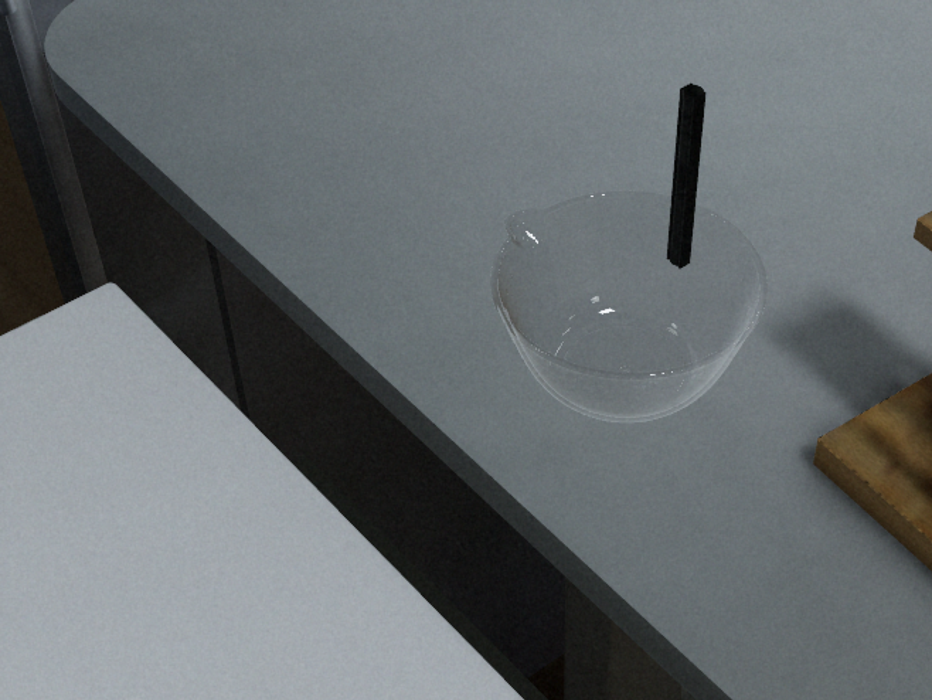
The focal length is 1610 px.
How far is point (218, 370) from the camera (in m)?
0.892
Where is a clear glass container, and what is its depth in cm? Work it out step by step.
Pixel: (614, 359)
Edges: (509, 333), (764, 272)
Size in pixels = sqrt((764 - 509)**2 + (333 - 272)**2) = 262 px
Physical size ~ 8.7 cm
Depth = focal length * physical size / size in pixels = 1610 * 8.7 / 262 = 53.5 cm
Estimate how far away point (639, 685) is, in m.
1.171
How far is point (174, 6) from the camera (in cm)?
68.5
